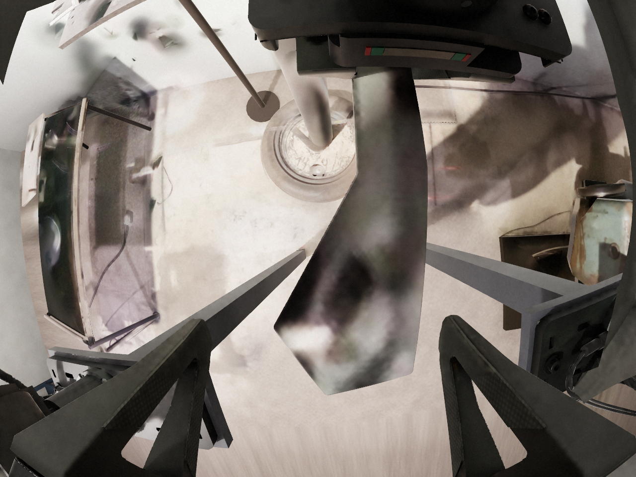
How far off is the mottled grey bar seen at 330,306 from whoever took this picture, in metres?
approximately 0.150 metres
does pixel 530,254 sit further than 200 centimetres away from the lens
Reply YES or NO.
NO
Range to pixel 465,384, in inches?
approximately 3.3 inches
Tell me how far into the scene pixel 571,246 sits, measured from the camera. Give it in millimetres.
approximately 790 millimetres
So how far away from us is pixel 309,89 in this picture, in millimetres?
approximately 589 millimetres
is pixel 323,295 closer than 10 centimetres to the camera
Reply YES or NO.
NO
